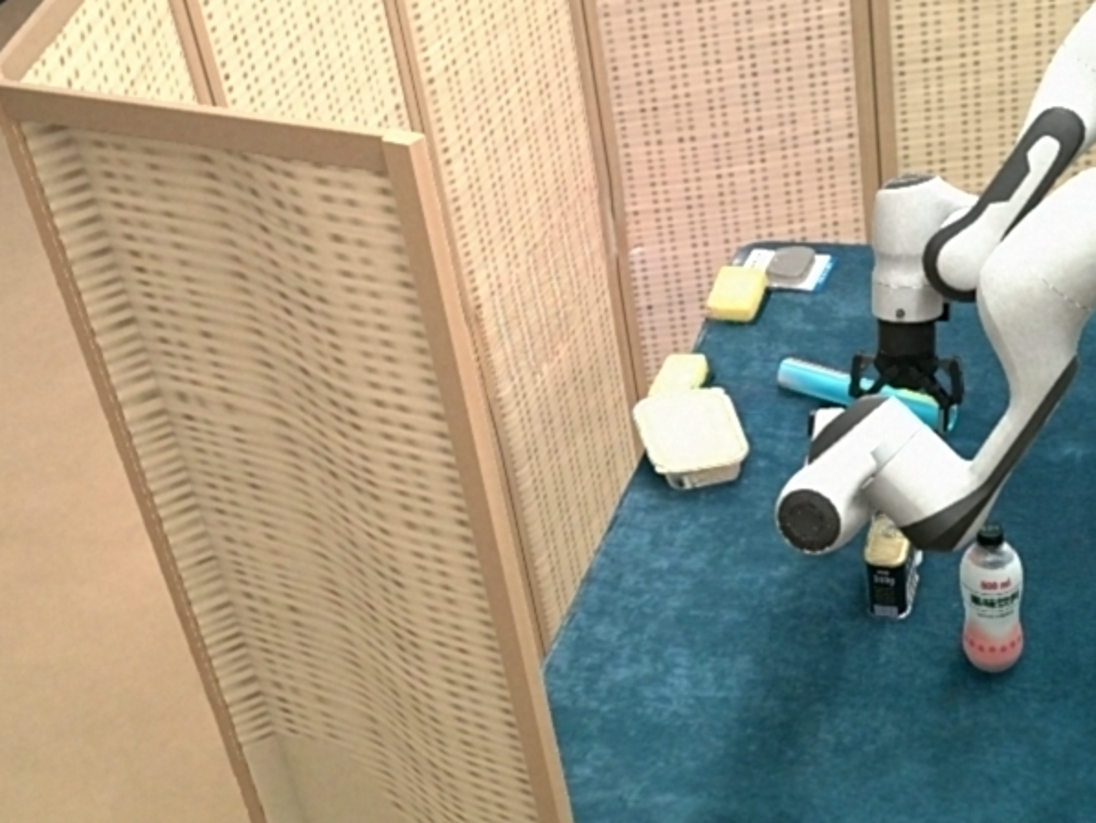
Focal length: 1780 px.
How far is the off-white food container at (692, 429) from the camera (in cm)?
256.9
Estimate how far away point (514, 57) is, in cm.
288.6
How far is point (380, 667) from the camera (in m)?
1.86
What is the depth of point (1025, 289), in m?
1.70
